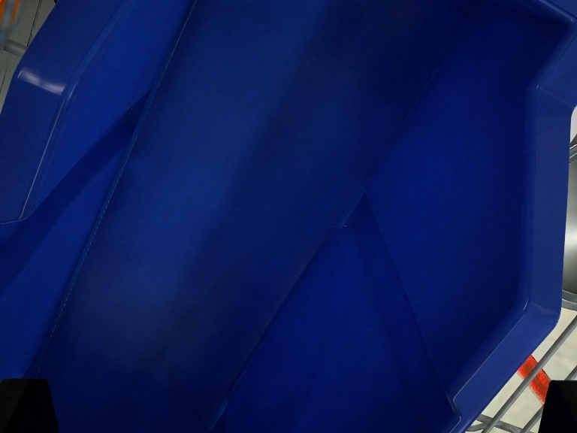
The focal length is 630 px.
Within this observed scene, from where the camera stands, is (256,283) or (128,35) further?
(256,283)

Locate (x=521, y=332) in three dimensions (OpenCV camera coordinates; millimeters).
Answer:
(58, 29, 158)

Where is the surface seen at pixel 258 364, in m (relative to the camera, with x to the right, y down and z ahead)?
(-0.015, 0.071, 0.304)

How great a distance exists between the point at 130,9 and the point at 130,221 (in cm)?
14.9

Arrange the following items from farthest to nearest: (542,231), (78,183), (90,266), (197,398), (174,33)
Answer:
(197,398)
(90,266)
(174,33)
(78,183)
(542,231)

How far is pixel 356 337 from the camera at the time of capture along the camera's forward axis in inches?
8.87

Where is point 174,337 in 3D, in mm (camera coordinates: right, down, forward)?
(-56, 59, 309)

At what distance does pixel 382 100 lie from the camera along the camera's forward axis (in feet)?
0.84

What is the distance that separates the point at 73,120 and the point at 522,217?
11.5 centimetres

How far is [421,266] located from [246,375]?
14.1 centimetres

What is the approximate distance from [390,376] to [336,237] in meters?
0.09

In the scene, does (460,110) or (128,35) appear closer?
(128,35)

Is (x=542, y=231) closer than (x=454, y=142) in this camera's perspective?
Yes

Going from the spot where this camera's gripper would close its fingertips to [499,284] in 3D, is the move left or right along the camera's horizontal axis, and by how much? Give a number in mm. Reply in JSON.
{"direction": "right", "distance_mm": 53}

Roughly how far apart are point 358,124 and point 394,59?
29mm

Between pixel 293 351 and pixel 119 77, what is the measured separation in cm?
14.7

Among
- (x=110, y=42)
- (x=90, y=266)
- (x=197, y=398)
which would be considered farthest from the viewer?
(x=197, y=398)

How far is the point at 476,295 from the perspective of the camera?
17.2 cm

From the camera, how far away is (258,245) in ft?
0.94

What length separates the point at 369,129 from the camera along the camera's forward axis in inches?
10.32

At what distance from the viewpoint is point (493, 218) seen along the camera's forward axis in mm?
179

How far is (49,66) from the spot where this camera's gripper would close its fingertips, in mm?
79

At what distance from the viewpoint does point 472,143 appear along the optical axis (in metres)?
0.20

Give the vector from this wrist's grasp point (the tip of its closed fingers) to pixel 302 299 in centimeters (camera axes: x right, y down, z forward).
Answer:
(0.4, 0.7, 16.1)

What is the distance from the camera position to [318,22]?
0.24 meters

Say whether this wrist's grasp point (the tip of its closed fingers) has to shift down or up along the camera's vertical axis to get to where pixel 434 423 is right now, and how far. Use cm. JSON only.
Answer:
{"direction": "down", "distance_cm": 2.8}

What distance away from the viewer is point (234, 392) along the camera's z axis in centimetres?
32.0
